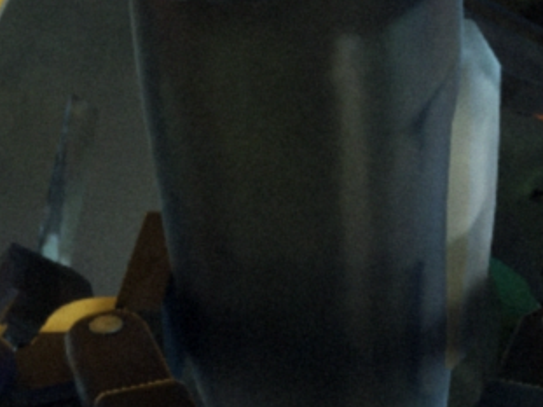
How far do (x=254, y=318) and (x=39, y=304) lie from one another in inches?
13.74

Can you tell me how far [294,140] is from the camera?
15.8 centimetres

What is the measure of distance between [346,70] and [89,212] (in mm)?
1376

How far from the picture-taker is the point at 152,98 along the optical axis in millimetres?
164

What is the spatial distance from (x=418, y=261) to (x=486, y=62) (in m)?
0.031

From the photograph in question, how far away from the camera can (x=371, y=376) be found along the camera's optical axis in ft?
0.646

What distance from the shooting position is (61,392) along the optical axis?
173 mm

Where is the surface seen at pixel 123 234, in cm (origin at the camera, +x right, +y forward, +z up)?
(-18.5, 153.0, -3.9)

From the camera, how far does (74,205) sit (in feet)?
1.917

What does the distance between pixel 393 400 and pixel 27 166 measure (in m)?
1.297

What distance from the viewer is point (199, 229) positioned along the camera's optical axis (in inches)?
6.96

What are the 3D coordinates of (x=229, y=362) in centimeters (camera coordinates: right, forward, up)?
(-0.7, 20.0, -2.6)

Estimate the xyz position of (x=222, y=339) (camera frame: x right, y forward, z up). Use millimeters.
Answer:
(-8, 196, -22)

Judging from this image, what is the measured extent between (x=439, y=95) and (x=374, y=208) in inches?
0.76

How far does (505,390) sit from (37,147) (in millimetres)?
1324

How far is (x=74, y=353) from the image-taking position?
172 millimetres

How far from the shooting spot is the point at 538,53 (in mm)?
337

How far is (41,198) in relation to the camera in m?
1.494
